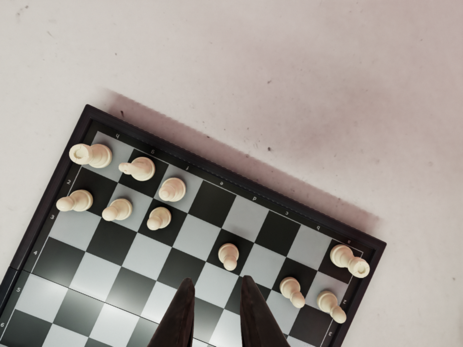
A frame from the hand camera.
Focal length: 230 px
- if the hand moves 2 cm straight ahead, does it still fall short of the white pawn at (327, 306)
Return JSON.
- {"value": true}
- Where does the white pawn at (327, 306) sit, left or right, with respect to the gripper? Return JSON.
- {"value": "right"}
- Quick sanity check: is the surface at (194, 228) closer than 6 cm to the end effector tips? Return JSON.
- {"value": false}
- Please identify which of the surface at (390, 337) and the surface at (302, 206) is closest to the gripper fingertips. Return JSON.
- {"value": "surface at (302, 206)"}
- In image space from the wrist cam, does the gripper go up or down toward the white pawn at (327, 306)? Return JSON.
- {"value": "down"}
